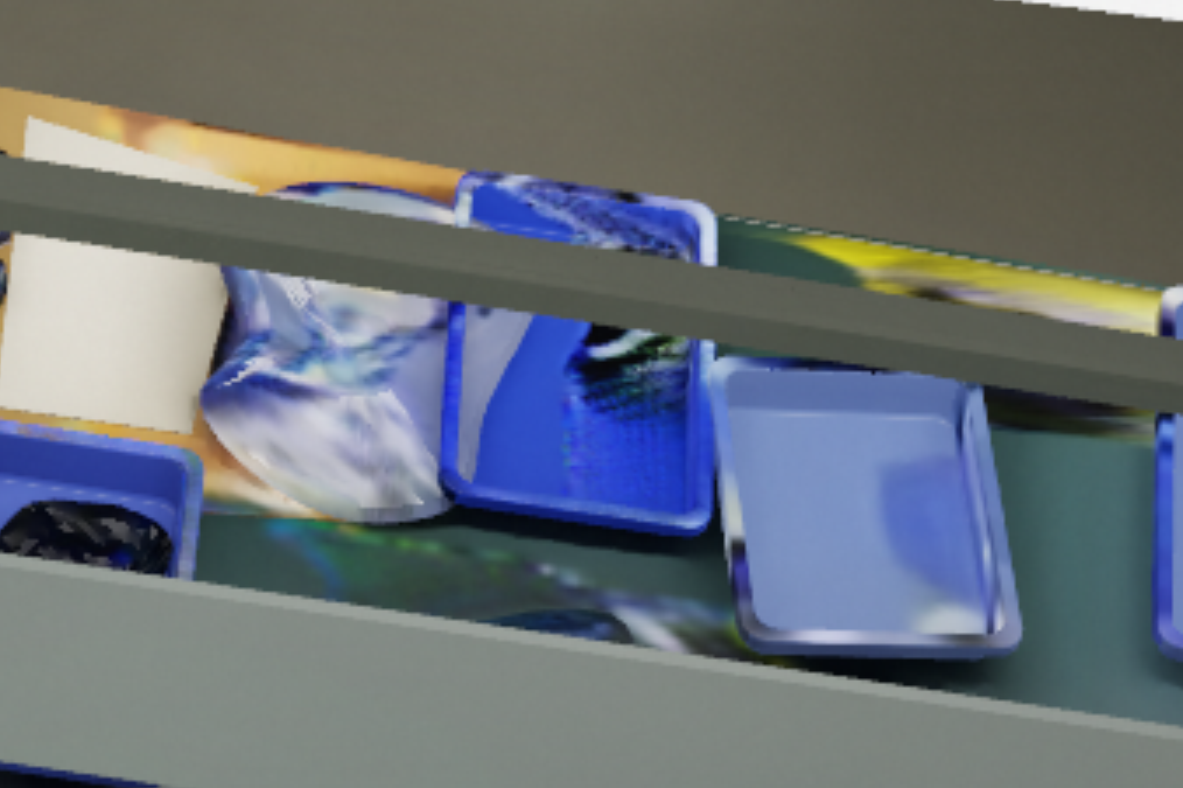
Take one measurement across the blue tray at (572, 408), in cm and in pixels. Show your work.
Real size ≈ 27.2 cm
Edges: (441, 401), (713, 440)
Apparent size = √((713 − 441)² + (440 − 401)²) = 275 px
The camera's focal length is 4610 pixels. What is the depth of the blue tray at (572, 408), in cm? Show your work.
Depth = focal length × real size ÷ apparent size = 4610 × 27.2 ÷ 275 = 456.0 cm
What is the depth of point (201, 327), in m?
4.616
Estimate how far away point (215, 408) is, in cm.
452.9
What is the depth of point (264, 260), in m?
3.321
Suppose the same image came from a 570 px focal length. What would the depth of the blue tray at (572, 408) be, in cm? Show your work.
Depth = focal length × real size ÷ apparent size = 570 × 27.2 ÷ 275 = 56.4 cm
